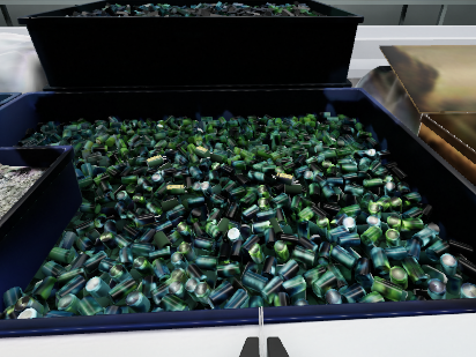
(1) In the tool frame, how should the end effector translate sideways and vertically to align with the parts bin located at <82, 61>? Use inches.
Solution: 7.8 inches to the left / 3.7 inches up
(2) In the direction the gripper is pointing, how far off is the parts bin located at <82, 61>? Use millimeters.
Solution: 274 millimeters
